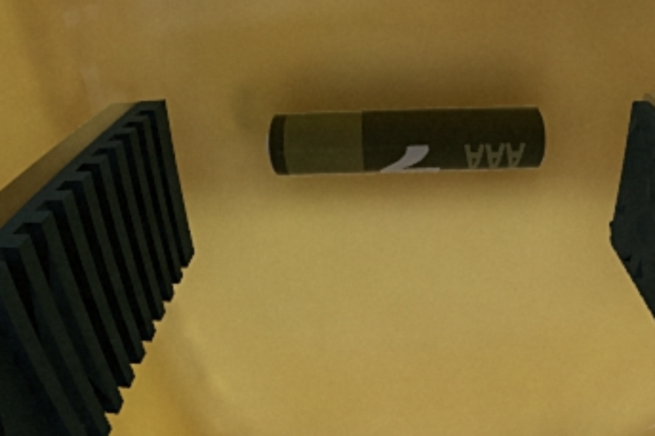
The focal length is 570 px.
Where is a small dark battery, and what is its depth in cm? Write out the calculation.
Position in the image: (320, 141)
Opposite edges: (266, 144), (546, 136)
Span in the image = √((546 − 266)² + (144 − 136)²) = 280 px
Real span ≈ 4.4 cm
Depth = focal length × real span ÷ span in the image = 570 × 4.4 ÷ 280 = 9.0 cm
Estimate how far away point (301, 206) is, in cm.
10.2
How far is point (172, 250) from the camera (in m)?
0.072
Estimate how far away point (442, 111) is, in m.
0.088
